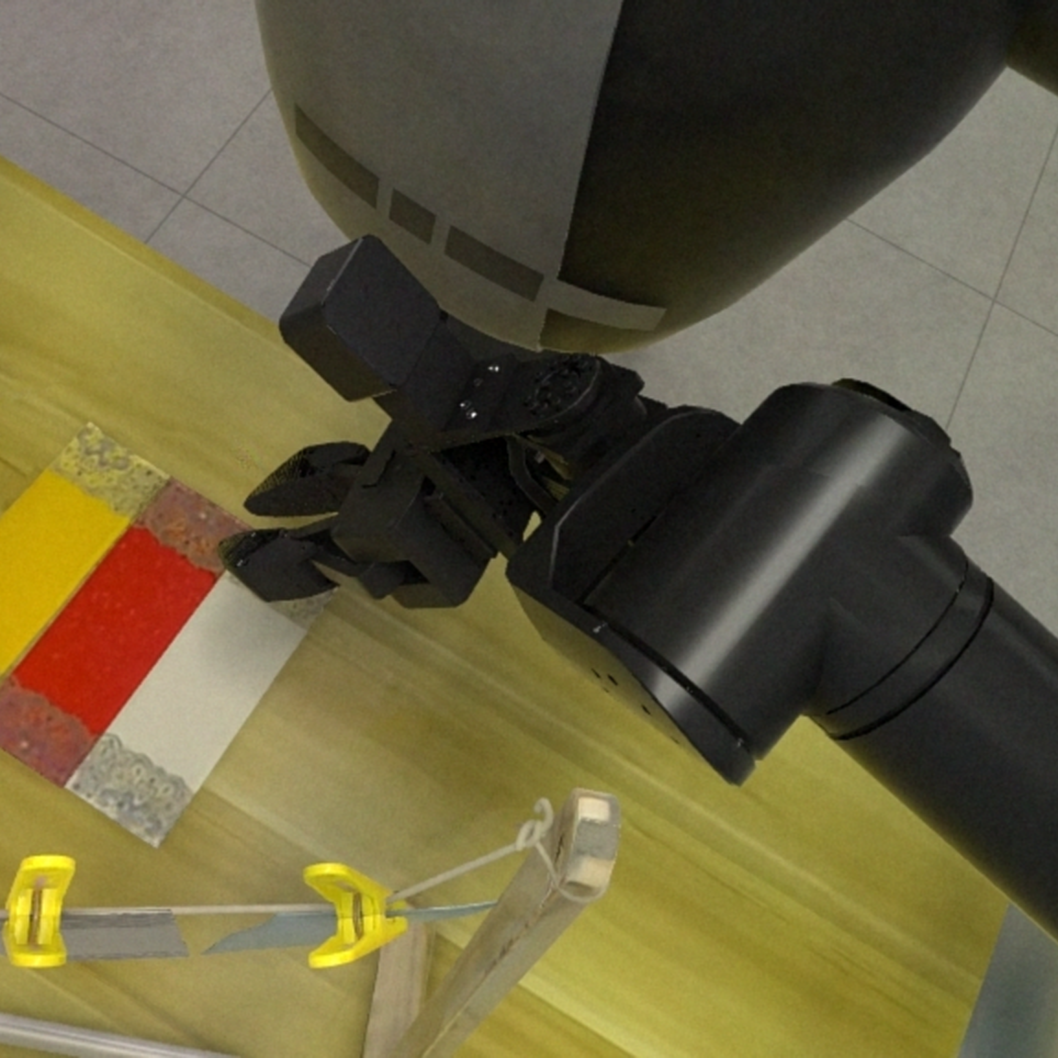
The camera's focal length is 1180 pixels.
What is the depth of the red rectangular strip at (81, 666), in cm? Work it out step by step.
True size ≈ 20.6 cm
Edge pixels: (14, 757), (208, 499)
Apparent size = sqrt((208 - 14)^2 + (757 - 499)^2) = 323 px
Distance = focal length * true size / apparent size = 1180 * 20.6 / 323 = 75.3 cm
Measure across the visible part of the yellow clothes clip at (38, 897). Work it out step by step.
True size ≈ 2.5 cm
Edge pixels: (31, 967), (43, 856)
Apparent size = sqrt((43 - 31)^2 + (967 - 856)^2) = 112 px
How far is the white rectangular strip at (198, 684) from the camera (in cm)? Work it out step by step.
True size ≈ 6.9 cm
Edge pixels: (160, 657), (247, 719)
Apparent size = sqrt((247 - 160)^2 + (719 - 657)^2) = 107 px
Distance = focal length * true size / apparent size = 1180 * 6.9 / 107 = 76.1 cm
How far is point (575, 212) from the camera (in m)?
0.453
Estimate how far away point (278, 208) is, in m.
1.788
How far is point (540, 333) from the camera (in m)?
0.551
